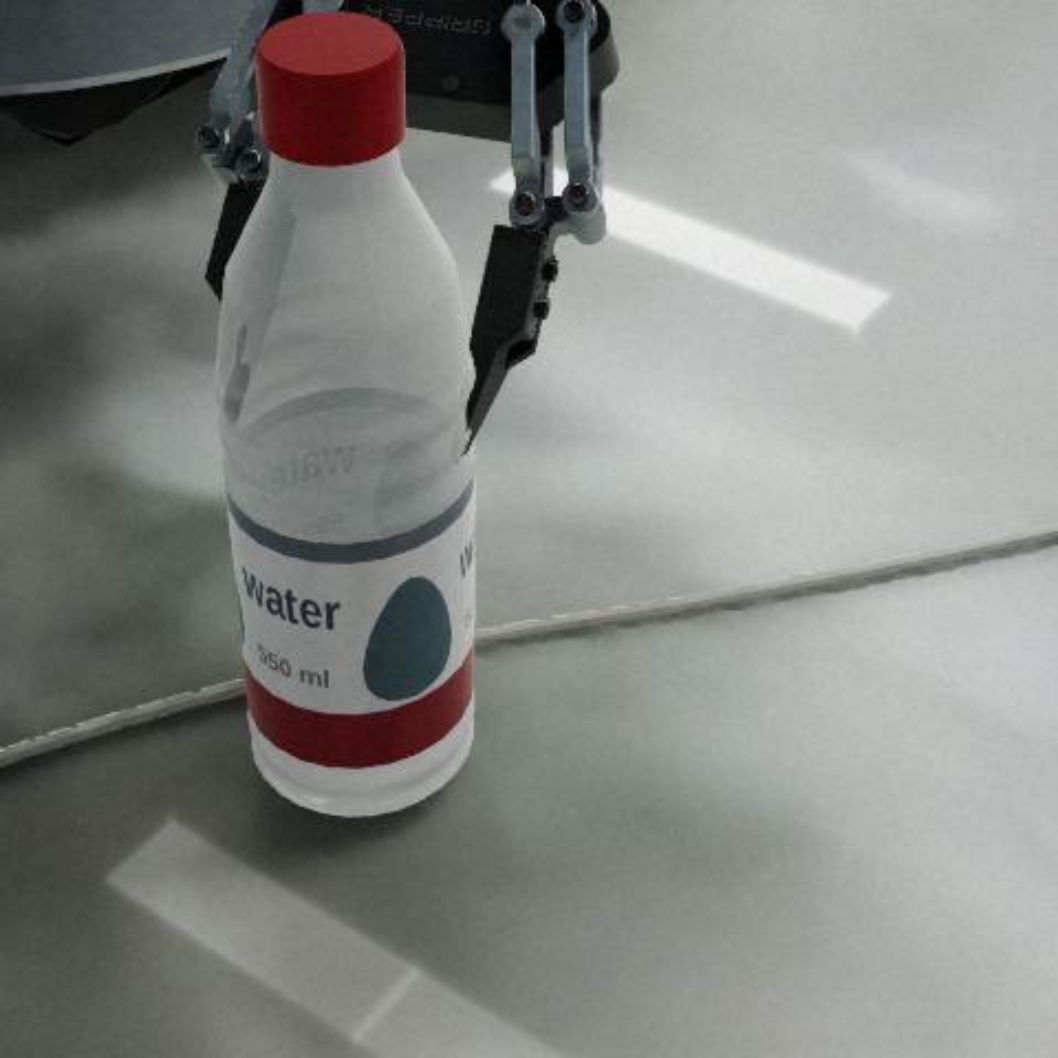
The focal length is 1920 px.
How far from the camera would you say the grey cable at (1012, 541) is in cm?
about 63.0 centimeters
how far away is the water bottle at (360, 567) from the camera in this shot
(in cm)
about 46.8 centimeters
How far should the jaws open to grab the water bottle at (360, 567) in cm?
about 6.2 centimeters
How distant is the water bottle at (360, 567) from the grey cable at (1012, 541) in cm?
about 25.4 centimeters
